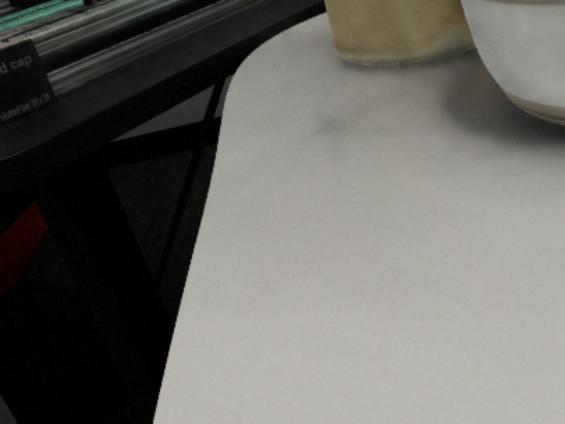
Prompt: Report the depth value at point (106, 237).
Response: 86.2 cm

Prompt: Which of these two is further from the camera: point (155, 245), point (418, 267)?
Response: point (155, 245)

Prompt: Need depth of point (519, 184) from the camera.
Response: 20.4 cm

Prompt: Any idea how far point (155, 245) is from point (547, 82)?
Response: 184.7 cm

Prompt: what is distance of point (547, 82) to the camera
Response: 21.2 cm

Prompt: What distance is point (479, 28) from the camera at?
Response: 23.0 cm

